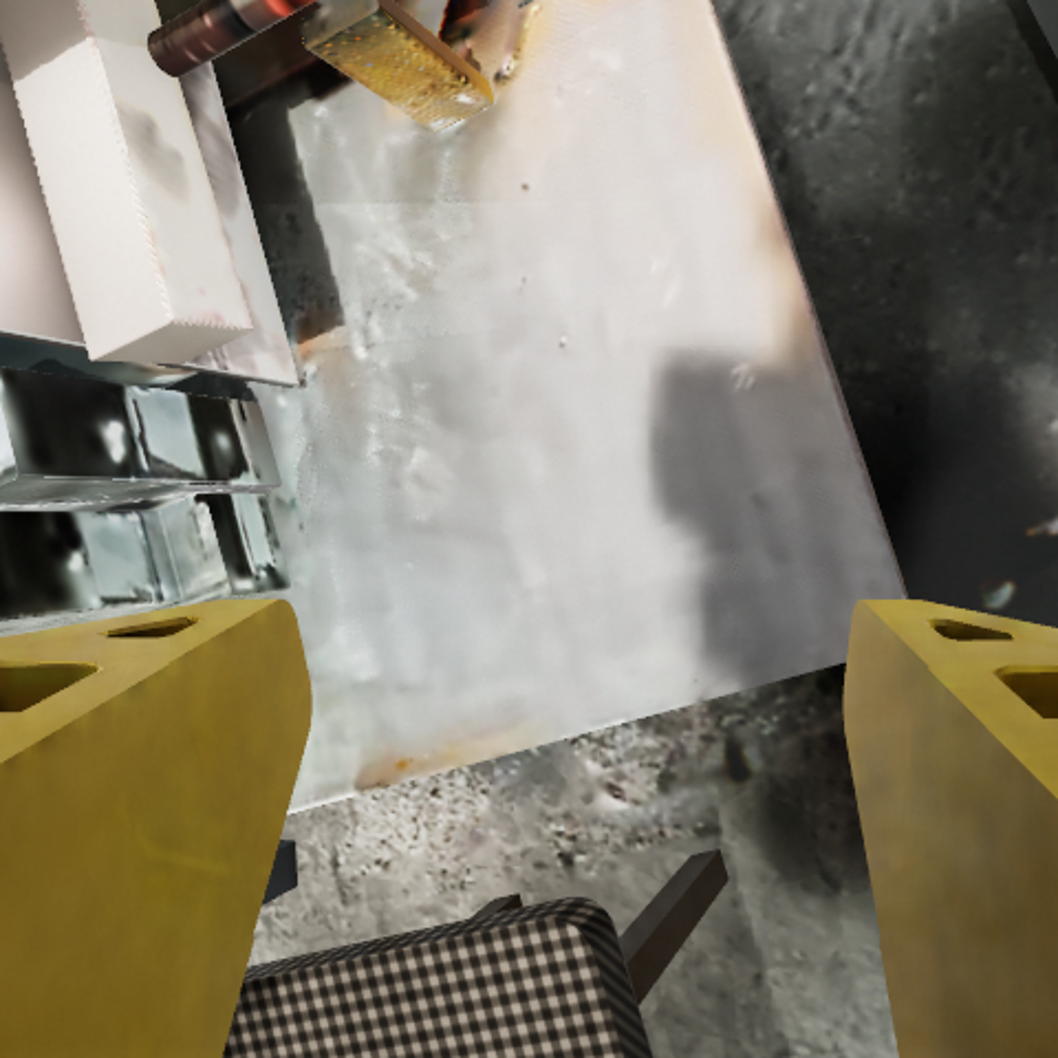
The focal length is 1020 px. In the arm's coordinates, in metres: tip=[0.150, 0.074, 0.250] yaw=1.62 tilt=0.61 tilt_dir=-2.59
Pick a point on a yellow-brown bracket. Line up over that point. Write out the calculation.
Yellow-brown bracket: pixel (331, 29)
Going straight down, the gripper lands at: (879, 545)
Gap right in the image ≈ -0.162 m
Gap up in the image ≈ 0.162 m
Image right, in the arm's axes = (cos(yaw), sin(yaw)) = (cos(1.62), sin(1.62)) = (-0.049, 0.999)
Image up, in the arm's axes = (-sin(yaw), cos(yaw)) = (-0.999, -0.049)
Move = gap right × image right + gap up × image up = -0.162 × (-0.049, 0.999) + 0.162 × (-0.999, -0.049) = (-0.154, -0.170) m
Target = tip + move = (0.150, 0.074) + (-0.154, -0.170) = (-0.004, -0.096) m
Distance to move = √((-0.154)² + (-0.170)²) = 0.229 m
Already lined up (within 0.02 m)? 0.229 ≥ 0.02, so no
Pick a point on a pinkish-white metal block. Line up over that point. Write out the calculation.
Pinkish-white metal block: pixel (137, 155)
Going straight down, the gripper lands at: (879, 545)
Gap right in the image ≈ -0.216 m
Gap up in the image ≈ 0.121 m
Image right, in the arm's axes = (cos(yaw), sin(yaw)) = (cos(1.62), sin(1.62)) = (-0.049, 0.999)
Image up, in the arm's axes = (-sin(yaw), cos(yaw)) = (-0.999, -0.049)
Move = gap right × image right + gap up × image up = -0.216 × (-0.049, 0.999) + 0.121 × (-0.999, -0.049) = (-0.110, -0.222) m
Target = tip + move = (0.150, 0.074) + (-0.110, -0.222) = (0.040, -0.148) m
Distance to move = √((-0.110)² + (-0.222)²) = 0.248 m
Already lined up (within 0.02 m)? 0.248 ≥ 0.02, so no
